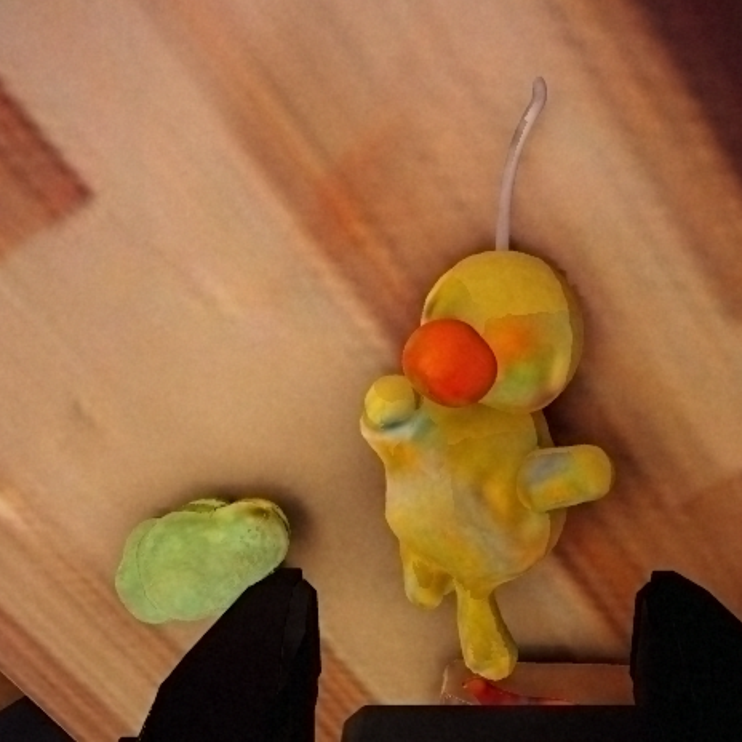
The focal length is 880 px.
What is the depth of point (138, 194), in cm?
17.6
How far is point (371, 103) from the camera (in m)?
0.168
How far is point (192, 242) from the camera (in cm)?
18.0
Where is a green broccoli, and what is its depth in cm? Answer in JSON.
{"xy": [248, 539], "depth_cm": 18.2}
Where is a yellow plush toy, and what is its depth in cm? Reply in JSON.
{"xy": [480, 450], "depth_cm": 16.1}
